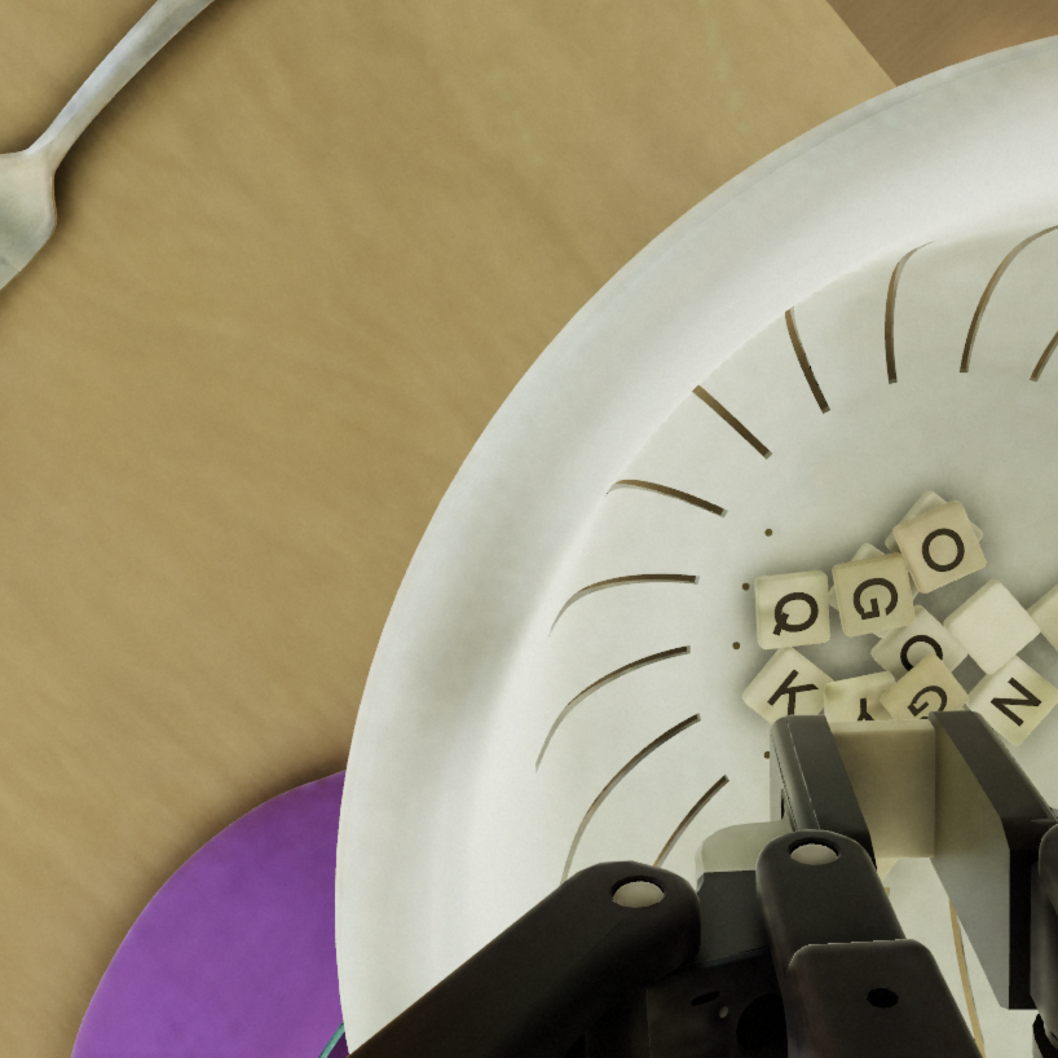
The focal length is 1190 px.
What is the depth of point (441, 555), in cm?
16.5
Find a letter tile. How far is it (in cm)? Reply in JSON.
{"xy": [944, 538], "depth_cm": 30.5}
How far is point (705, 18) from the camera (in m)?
0.311
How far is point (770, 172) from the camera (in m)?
0.160
